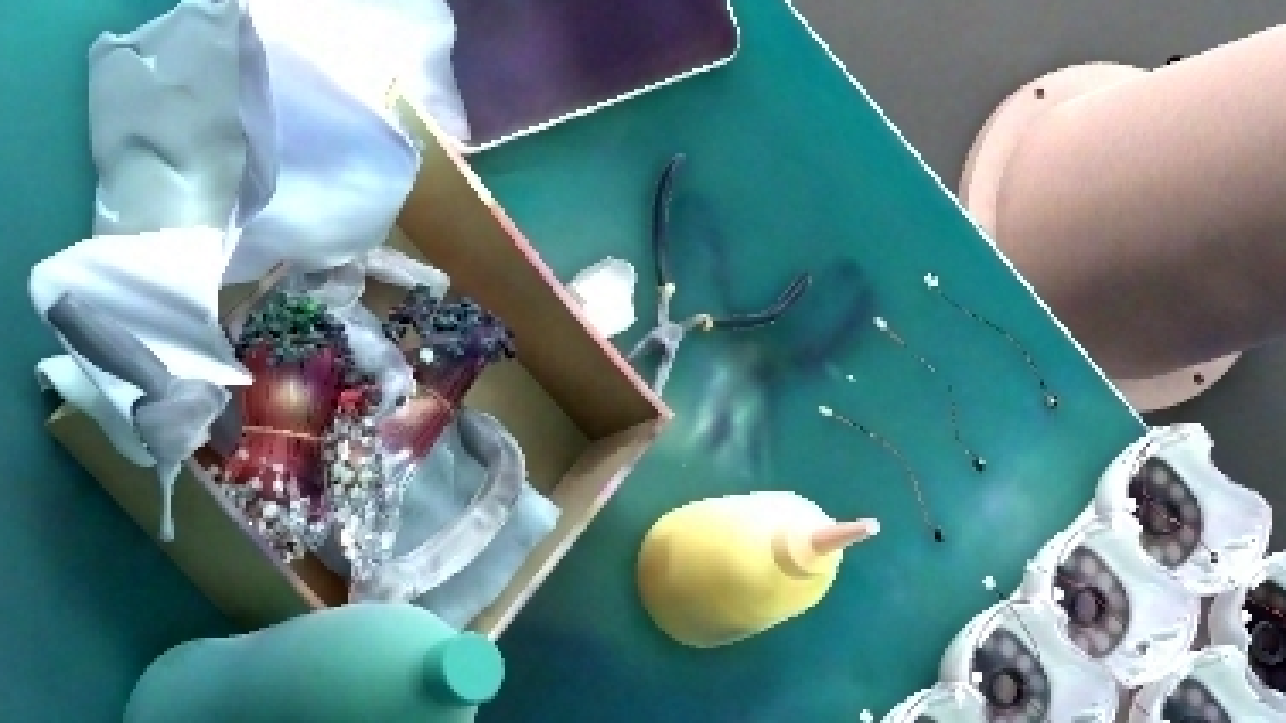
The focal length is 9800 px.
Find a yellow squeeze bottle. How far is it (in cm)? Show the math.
Location: (700, 561)
Endpoints: (713, 498), (751, 634)
Span in the image = √((751 − 713)² + (634 − 498)²) = 141 px
Physical span ≈ 6.4 cm
Depth = focal length × physical span ÷ span in the image = 9800 × 6.4 ÷ 141 = 444.8 cm
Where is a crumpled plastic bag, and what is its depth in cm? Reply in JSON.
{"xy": [230, 189], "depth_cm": 429.2}
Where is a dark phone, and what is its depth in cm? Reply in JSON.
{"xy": [605, 15], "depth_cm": 452.0}
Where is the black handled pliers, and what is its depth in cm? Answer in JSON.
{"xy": [660, 335], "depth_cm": 450.7}
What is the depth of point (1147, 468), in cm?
463.2
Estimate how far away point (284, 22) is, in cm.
435.2
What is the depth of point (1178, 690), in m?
4.617
